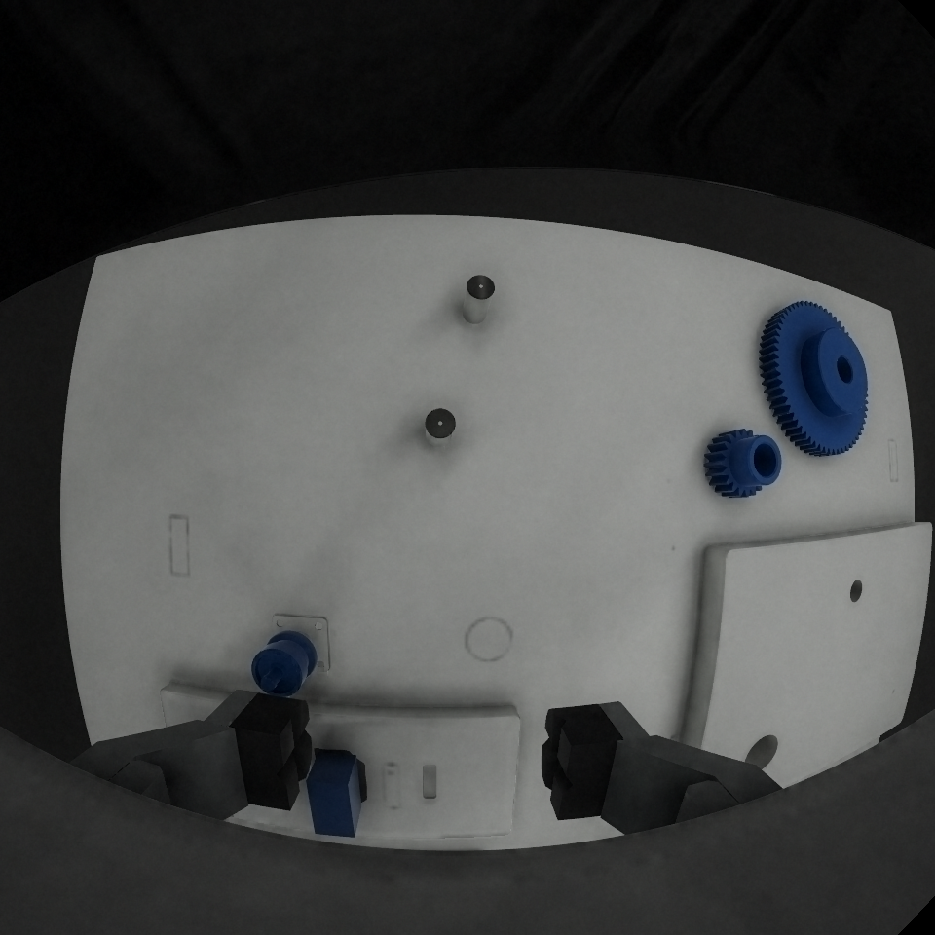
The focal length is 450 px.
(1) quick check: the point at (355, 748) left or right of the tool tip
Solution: For alignment with the point at (355, 748), the direction of travel is left.
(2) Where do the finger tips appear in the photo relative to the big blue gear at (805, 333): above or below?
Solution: In the photo, the finger tips are below the big blue gear at (805, 333).
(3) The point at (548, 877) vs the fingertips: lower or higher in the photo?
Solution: The point at (548, 877) is lower in the photo.
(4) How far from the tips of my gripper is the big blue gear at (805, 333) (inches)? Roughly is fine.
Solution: The gap between the jaw tips and the big blue gear at (805, 333) is about 7in.
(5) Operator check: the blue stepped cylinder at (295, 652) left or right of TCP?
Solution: Measured against the claw, the blue stepped cylinder at (295, 652) lies left.
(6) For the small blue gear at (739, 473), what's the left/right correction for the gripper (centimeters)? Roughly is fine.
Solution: The off-center distance of the small blue gear at (739, 473) from the gripper centerline is 10cm right.
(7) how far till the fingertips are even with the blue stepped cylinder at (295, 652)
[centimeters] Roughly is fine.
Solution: The remaining forward travel before the fingers are even with the blue stepped cylinder at (295, 652) is 2cm.
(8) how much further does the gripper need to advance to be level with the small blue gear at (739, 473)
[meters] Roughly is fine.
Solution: Counting only the direction the gripper points, the small blue gear at (739, 473) is ahead of the jaw tips by 0.04m.
